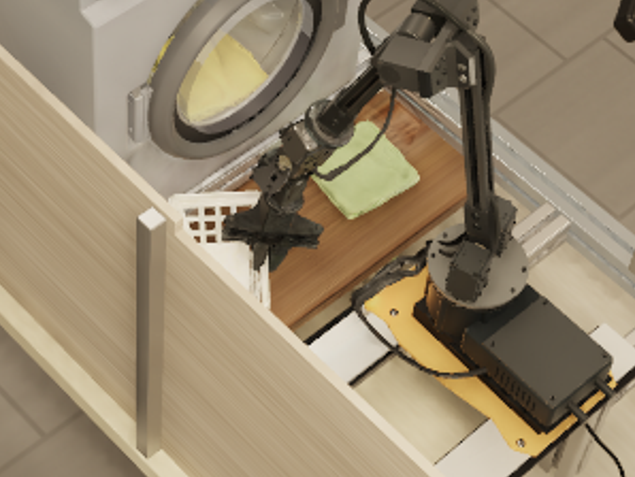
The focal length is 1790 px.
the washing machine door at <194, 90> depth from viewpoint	1.8 m
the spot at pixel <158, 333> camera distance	1.7 m
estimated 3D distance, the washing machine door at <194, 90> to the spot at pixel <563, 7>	1.7 m
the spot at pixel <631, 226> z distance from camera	3.1 m
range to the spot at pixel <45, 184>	1.8 m
